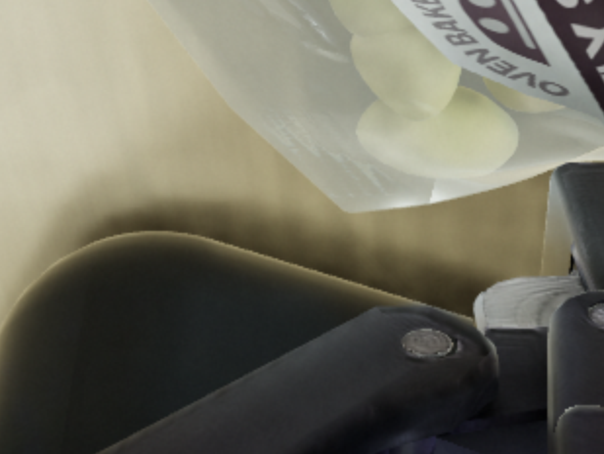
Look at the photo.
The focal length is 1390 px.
- the depth at the spot at pixel (561,34)?
- The camera is 174 millimetres from the spot at pixel (561,34).
- Need to know the nearer one: the spot at pixel (386,384) or the spot at pixel (544,261).
- Looks like the spot at pixel (386,384).
- For this image, determine the depth of the spot at pixel (511,317).
- Roughly 137 millimetres.
- Camera distance of the spot at pixel (171,361)?
- Estimated at 199 millimetres.
- Estimate depth: the spot at pixel (436,374).
- Maybe 117 millimetres.
- how far away is the spot at pixel (436,374) from the spot at pixel (188,415)
- approx 22 millimetres
- Tell me the distance from the viewpoint to the spot at pixel (188,415).
- The spot at pixel (188,415) sits about 110 millimetres away.
